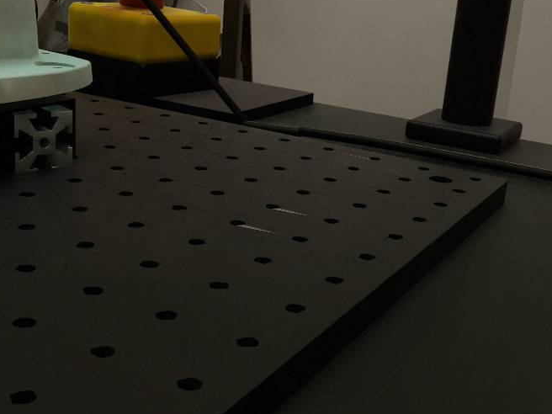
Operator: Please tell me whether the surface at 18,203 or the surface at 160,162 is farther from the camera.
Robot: The surface at 160,162
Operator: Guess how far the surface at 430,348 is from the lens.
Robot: 23.9 centimeters
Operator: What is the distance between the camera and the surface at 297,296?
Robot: 23.7 centimeters
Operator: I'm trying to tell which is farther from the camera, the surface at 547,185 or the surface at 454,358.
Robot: The surface at 547,185
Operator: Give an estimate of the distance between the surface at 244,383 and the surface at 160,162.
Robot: 19.0 centimeters
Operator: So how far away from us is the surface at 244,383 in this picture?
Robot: 18.9 centimeters
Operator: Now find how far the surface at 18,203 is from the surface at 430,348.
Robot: 15.6 centimeters
